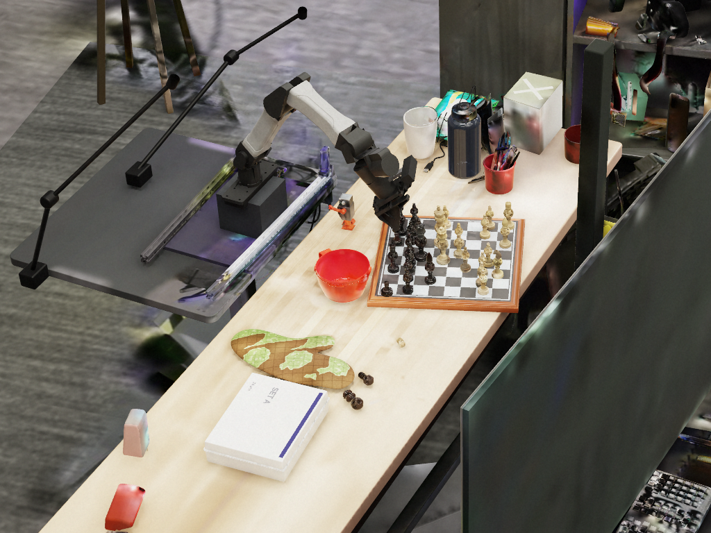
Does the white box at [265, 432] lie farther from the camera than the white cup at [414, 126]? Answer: No.
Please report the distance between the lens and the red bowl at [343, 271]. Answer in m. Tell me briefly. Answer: The distance between the lens and the red bowl at [343, 271] is 4.44 meters.
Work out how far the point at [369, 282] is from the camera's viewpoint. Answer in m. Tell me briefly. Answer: The point at [369, 282] sits 4.44 meters from the camera.
